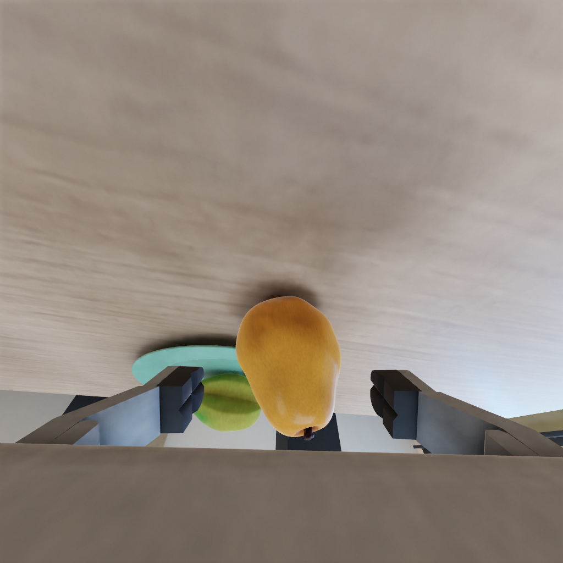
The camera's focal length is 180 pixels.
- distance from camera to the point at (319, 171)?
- 8.1cm
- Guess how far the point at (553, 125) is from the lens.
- 6.9cm
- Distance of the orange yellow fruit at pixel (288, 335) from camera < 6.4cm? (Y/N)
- N
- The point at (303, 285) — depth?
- 13.3cm
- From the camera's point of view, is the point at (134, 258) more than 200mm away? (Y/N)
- N
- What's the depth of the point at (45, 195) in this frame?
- 9.0cm
